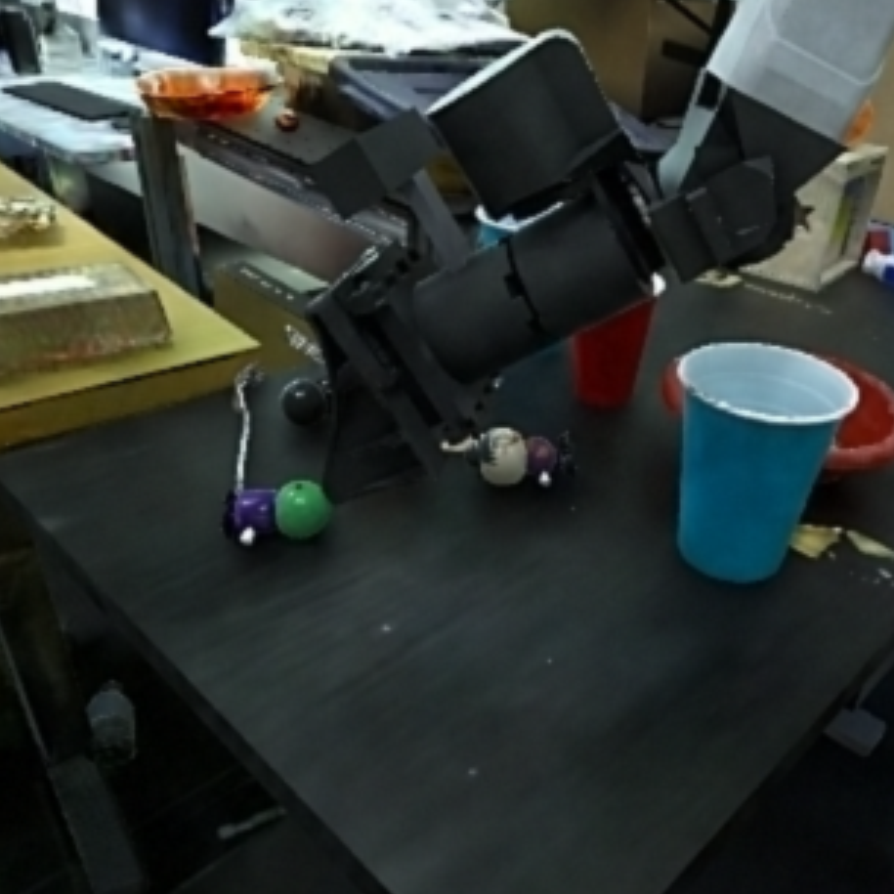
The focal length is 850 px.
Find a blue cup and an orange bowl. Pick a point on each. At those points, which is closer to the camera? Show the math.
Blue cup: pixel (754, 408), depth ≈ 50.9 cm
Orange bowl: pixel (168, 89), depth ≈ 115.2 cm
Compare the depths: 50.9 < 115.2
Closer: blue cup
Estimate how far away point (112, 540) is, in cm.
48.7
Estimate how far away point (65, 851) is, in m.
1.100
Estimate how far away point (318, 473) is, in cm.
56.3
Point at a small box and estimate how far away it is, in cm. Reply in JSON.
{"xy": [77, 323], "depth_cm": 60.6}
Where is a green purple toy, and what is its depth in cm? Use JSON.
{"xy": [262, 517], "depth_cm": 48.5}
